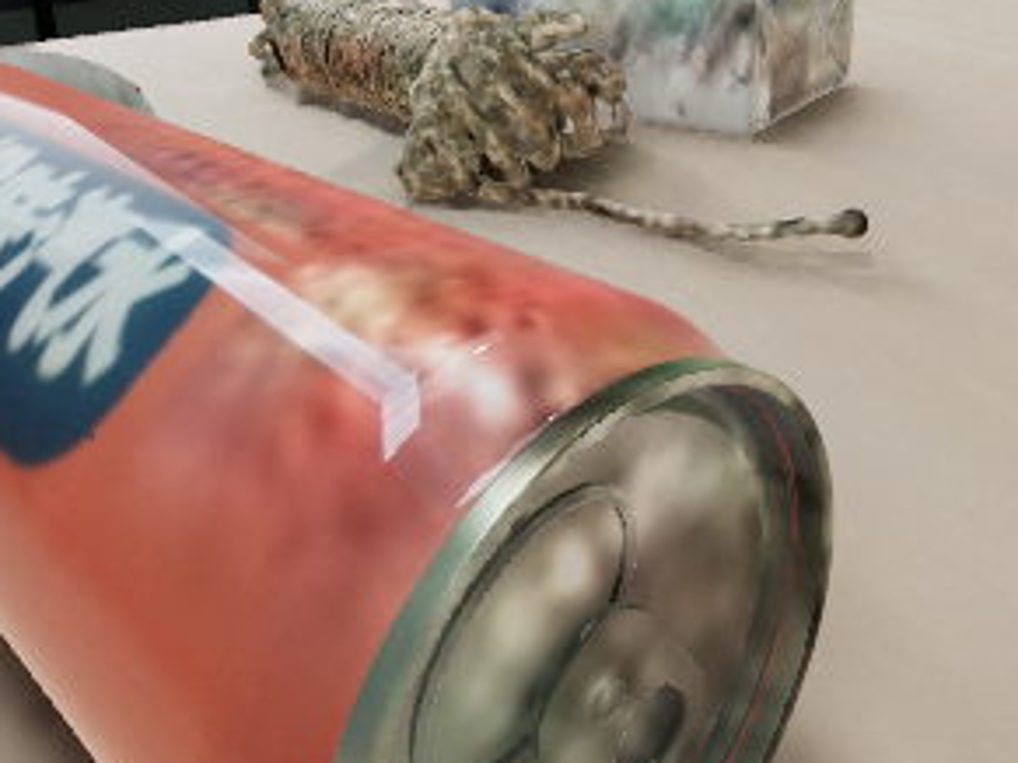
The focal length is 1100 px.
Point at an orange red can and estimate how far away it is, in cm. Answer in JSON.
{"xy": [495, 498], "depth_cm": 6.4}
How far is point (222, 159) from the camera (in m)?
0.114
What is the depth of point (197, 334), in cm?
8.3
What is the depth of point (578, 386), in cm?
7.1
